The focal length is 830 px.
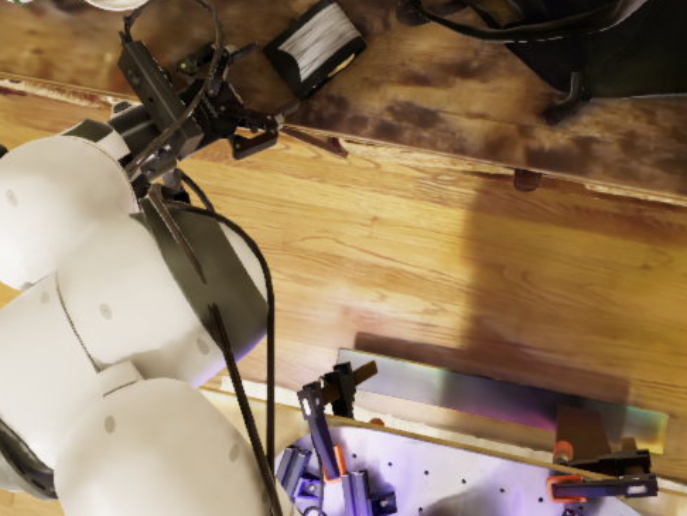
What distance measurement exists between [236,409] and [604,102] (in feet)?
1.86

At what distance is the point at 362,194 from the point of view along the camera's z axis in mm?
1845

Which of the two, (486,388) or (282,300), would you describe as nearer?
(486,388)

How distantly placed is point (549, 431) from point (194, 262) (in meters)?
1.41

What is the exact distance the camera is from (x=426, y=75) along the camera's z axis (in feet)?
3.41

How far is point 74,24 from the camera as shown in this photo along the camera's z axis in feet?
3.80

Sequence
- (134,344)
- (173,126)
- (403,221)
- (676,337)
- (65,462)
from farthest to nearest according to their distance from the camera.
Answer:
(403,221) > (676,337) > (173,126) > (134,344) > (65,462)

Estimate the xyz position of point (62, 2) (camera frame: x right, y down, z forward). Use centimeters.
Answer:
(-39.7, -36.2, 116.1)

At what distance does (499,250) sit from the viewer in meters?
1.77

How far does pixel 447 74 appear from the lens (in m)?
1.03

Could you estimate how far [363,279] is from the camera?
1845 millimetres

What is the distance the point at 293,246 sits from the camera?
188.5cm

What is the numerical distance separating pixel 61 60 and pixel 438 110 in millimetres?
543

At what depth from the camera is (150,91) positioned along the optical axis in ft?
2.96

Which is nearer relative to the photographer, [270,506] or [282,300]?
[270,506]

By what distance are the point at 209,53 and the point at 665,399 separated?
3.914 feet

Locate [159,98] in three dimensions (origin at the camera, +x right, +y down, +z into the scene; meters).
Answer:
(-0.201, -0.174, 0.897)
